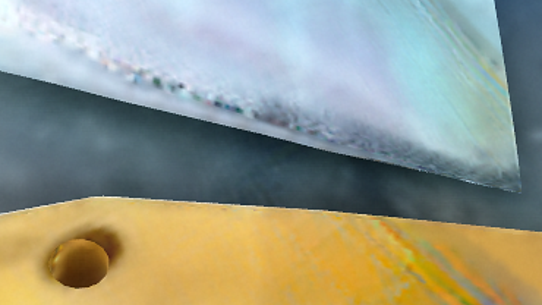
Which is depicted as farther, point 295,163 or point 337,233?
point 295,163

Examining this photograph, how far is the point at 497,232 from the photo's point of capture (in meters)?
0.145

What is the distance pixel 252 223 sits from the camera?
137mm

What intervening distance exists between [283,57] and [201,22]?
13 millimetres

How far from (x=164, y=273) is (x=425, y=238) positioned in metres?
0.035

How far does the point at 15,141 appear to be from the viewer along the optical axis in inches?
6.00

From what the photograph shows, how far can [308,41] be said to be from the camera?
0.519 ft

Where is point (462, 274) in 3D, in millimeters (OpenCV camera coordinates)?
(24, 16, 139)

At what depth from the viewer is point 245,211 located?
0.138 metres

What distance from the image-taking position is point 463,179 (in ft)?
0.526

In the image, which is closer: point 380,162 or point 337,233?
point 337,233

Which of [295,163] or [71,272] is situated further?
[295,163]

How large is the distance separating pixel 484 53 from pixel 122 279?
7.9 cm

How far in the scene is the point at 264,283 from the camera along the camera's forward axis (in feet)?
0.433

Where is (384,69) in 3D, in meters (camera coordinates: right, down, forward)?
(0.017, -0.012, 0.163)

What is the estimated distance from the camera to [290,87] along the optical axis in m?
0.154

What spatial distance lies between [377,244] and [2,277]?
0.155ft

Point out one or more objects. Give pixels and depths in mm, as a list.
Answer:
- white squeeze bottle (210, 25): 152 mm
